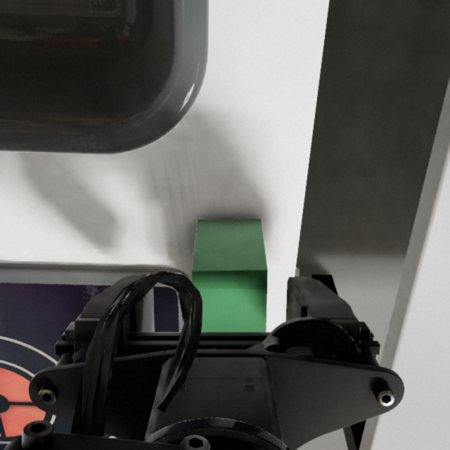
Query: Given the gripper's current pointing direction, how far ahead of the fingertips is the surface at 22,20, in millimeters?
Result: About 53 millimeters
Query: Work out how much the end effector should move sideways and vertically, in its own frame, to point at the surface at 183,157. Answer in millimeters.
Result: Left: 14 millimeters; up: 56 millimeters
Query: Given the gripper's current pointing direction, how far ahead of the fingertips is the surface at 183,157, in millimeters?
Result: About 7 millimeters
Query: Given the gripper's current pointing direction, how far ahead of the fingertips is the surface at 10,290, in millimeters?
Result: About 20 millimeters
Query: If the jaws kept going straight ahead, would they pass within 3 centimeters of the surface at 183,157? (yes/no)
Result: No
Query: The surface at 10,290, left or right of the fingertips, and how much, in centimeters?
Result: Left: 9.1 centimeters
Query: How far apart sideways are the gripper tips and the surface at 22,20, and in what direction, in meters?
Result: Left: 0.089 meters
